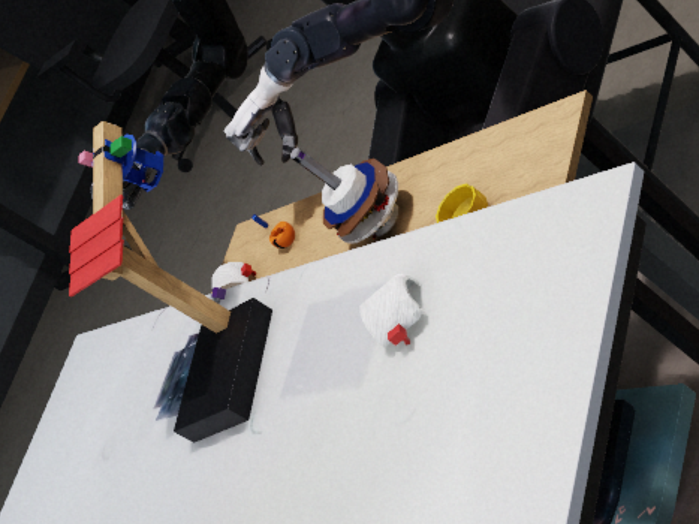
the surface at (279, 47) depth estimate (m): 1.7
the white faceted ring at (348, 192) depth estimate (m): 1.6
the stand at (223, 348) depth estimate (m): 1.6
